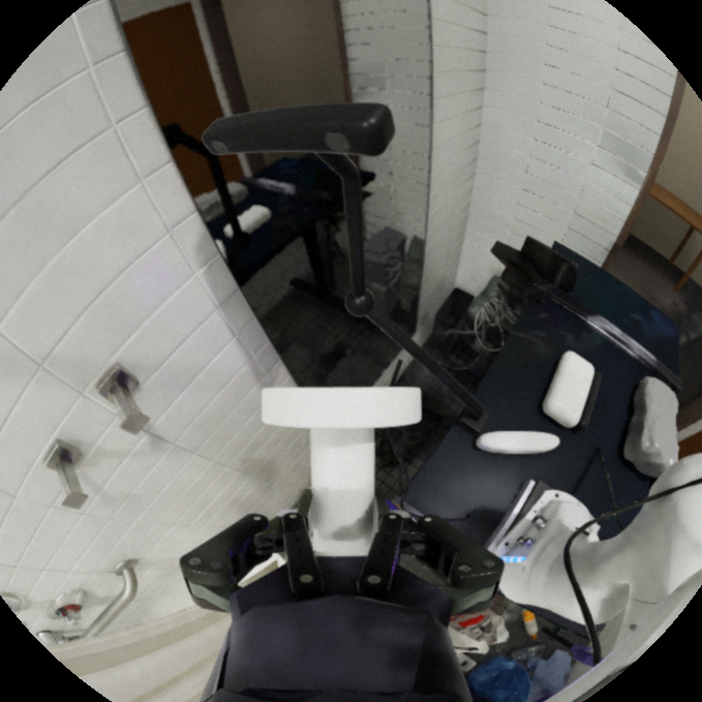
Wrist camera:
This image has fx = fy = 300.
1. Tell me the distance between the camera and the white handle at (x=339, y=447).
It's 17.3 cm away.
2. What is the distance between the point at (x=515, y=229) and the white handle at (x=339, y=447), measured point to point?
Close to 128.5 cm.
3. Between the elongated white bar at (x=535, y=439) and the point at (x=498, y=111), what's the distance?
Best guess: 106.7 cm.
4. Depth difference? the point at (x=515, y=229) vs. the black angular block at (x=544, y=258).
Around 41.6 cm deeper.
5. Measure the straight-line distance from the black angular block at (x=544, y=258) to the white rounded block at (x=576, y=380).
Straight line: 34.3 cm.
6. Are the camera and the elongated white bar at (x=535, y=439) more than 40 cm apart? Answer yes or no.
Yes.
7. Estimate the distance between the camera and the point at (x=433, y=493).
About 49.2 cm.
